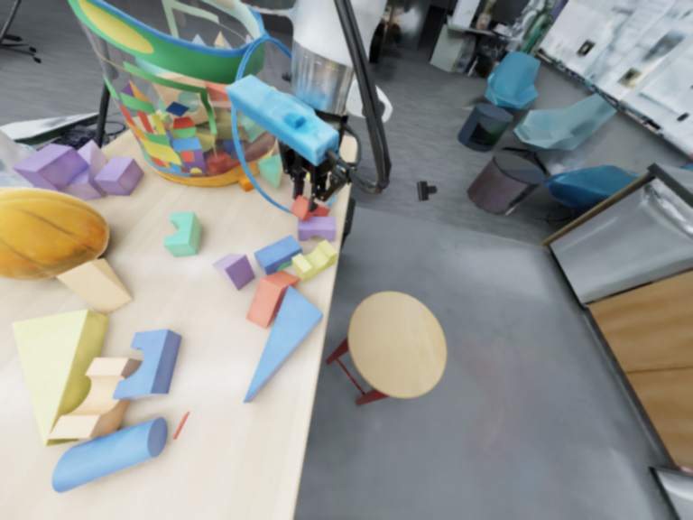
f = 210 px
- dist the small red block at (304, 216) to the blue cylinder block at (133, 452): 366 mm
- the small red block at (304, 216) range from camera: 402 mm
- the yellow building block at (65, 348) vs the stool at (384, 346) farther: The stool
- further back: the spot at (388, 199) or the blue cylinder block at (133, 452): The spot at (388, 199)
- nearer to lens (the spot at (5, 30) / the blue wedge block at (296, 318)): The blue wedge block at (296, 318)
- depth reading for the blue arch block at (159, 382): 260 mm
- depth margin the spot at (395, 349) over the spot at (222, 407): 392 mm
